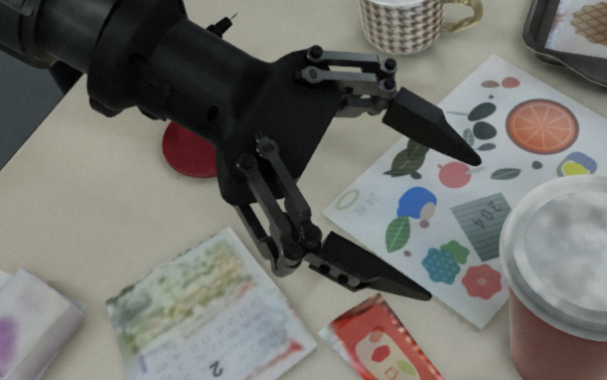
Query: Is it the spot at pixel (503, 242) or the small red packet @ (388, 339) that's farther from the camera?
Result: the small red packet @ (388, 339)
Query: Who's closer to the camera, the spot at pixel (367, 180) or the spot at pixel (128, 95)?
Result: the spot at pixel (128, 95)
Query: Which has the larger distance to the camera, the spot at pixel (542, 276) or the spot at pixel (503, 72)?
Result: the spot at pixel (503, 72)
